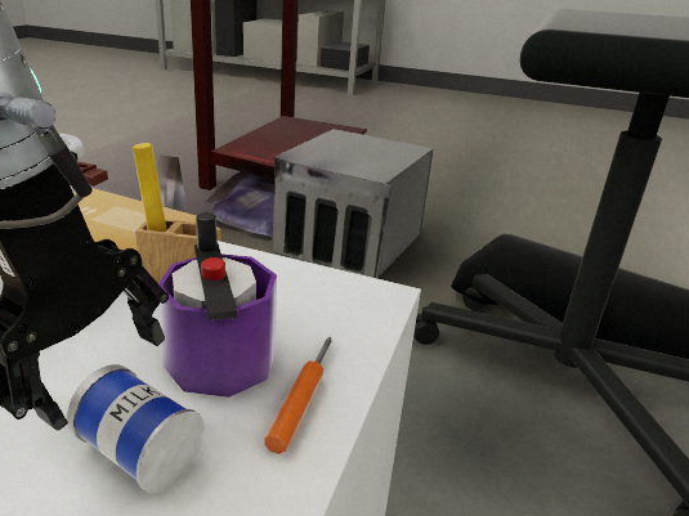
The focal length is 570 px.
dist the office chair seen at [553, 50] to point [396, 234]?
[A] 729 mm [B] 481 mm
[A] 729 mm
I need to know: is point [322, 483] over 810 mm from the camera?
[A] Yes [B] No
[B] No
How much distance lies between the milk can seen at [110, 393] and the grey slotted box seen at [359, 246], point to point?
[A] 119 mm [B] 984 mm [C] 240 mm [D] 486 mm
[B] 984 mm
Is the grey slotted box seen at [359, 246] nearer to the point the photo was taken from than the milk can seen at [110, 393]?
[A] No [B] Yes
[A] No
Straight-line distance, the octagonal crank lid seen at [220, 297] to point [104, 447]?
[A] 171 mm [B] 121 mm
[B] 121 mm
